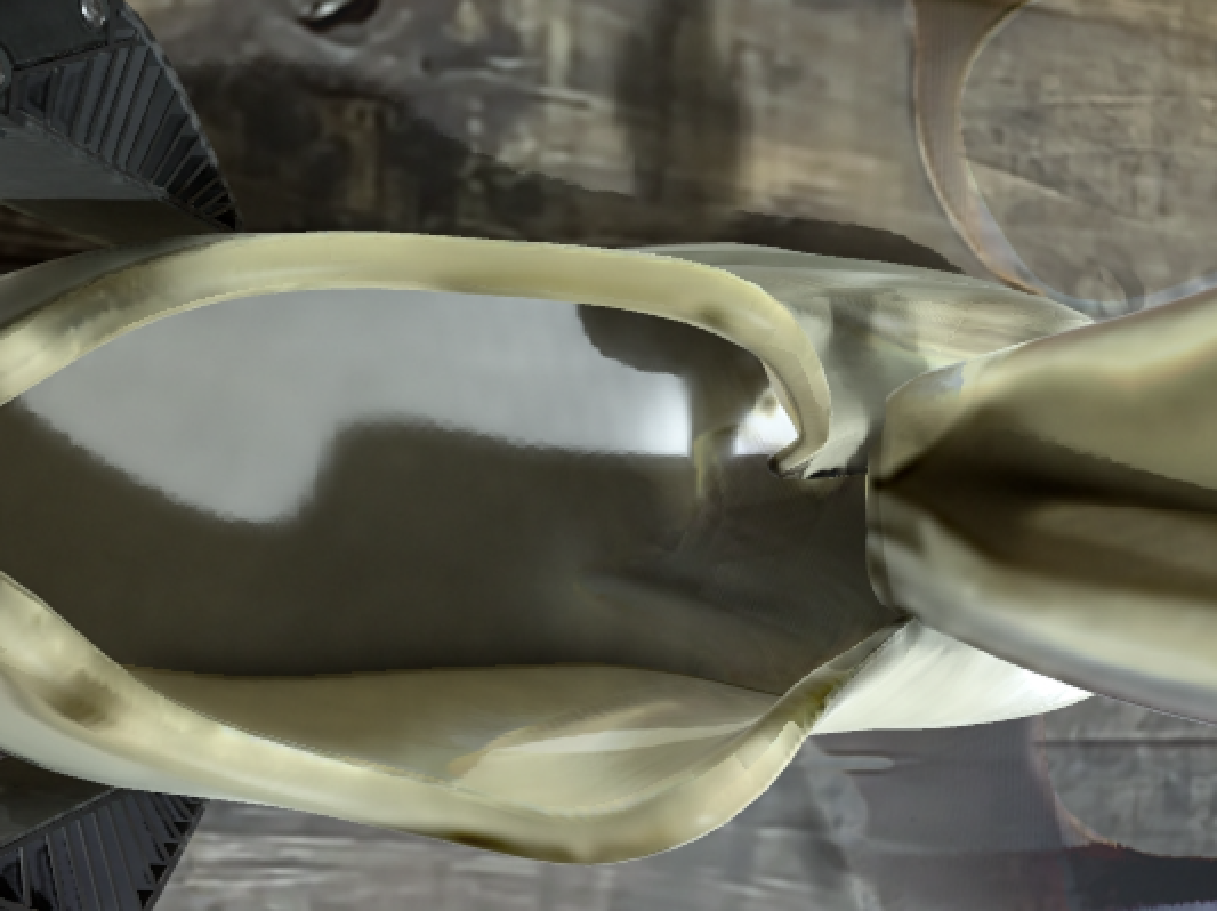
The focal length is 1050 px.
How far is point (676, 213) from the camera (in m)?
0.263
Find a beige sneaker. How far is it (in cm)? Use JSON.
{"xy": [1113, 508], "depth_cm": 16.8}
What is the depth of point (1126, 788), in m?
0.288
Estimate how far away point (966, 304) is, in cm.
22.4
